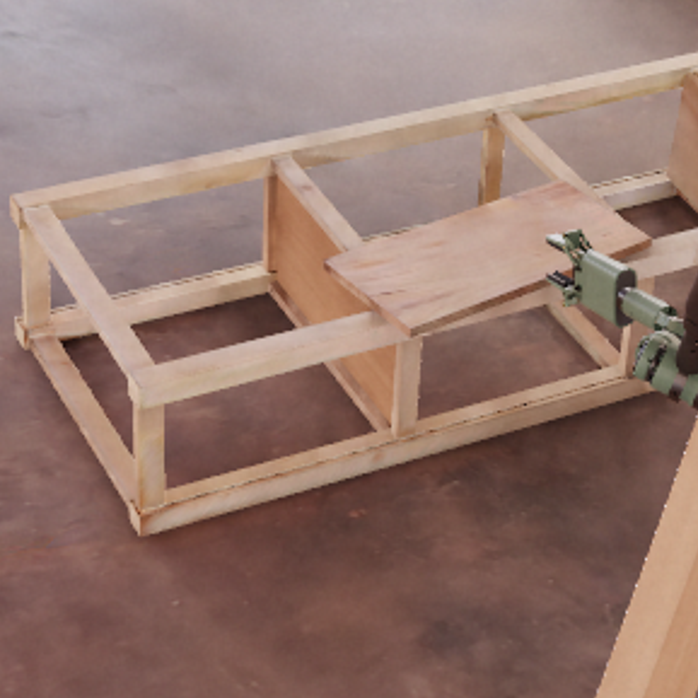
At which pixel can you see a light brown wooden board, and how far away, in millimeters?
(448, 271), 3833 millimeters

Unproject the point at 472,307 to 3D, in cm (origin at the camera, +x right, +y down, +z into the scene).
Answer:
(20.1, -6.7, 374.8)

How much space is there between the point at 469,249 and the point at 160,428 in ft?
2.05

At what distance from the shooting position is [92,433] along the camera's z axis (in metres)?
3.93

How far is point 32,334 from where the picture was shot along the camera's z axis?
4.14 metres

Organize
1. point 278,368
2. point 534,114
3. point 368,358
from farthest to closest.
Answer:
1. point 534,114
2. point 368,358
3. point 278,368

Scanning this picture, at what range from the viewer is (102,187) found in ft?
13.22

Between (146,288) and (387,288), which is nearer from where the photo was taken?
(387,288)

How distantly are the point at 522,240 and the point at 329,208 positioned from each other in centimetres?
35.1

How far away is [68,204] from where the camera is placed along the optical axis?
4008 millimetres

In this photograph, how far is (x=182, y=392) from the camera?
3.62 m

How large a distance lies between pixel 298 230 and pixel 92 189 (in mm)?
384

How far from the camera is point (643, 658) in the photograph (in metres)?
1.98

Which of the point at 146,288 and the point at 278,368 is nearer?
the point at 278,368

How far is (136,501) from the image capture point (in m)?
3.75

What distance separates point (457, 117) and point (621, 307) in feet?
2.69

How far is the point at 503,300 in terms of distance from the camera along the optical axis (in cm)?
378.4

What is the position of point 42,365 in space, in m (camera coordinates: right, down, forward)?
(-0.542, 0.029, 4.100)
